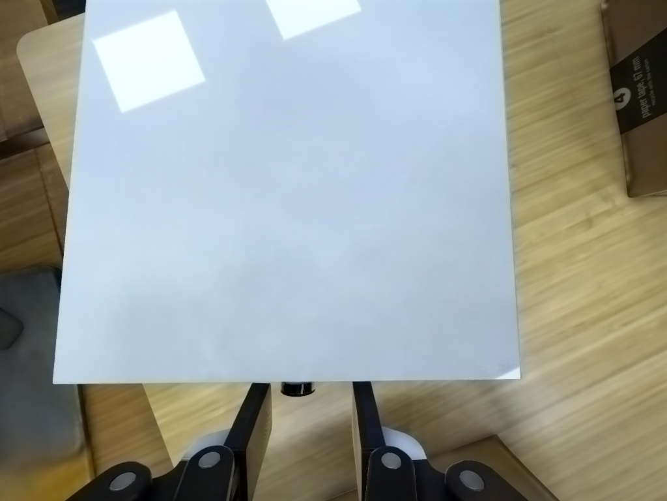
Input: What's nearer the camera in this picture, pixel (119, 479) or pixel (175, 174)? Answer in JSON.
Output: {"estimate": "pixel (119, 479)"}
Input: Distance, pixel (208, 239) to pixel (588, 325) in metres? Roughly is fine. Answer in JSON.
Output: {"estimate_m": 0.33}
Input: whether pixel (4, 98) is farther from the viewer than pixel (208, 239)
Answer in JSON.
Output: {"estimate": true}
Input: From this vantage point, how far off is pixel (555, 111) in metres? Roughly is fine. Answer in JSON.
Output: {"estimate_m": 0.29}
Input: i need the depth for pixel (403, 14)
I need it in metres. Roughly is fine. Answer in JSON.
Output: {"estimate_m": 0.11}
